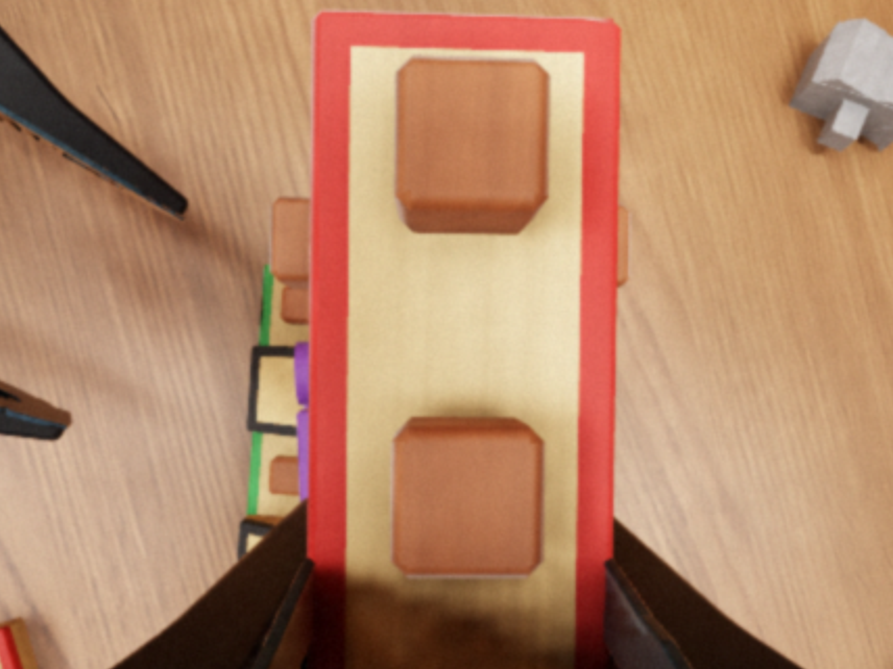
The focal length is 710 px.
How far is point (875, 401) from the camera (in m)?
0.314
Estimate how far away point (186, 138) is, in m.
0.284
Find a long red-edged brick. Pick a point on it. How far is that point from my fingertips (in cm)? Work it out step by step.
Where the fingertips would meet: pixel (452, 533), depth ≈ 9.7 cm
Long red-edged brick: pixel (412, 136), depth ≈ 6.0 cm
Forward = object depth - fingertip depth = 6.0 - 9.7 = -3.7 cm
Right of the fingertips ≈ -0.3 cm
Down from the fingertips ≈ -4.2 cm
Straight-line distance = √(forward² + right² + down²) = √((-3.7)² + (-0.3)² + (-4.2)²) = 5.6 cm
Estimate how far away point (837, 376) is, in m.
0.312
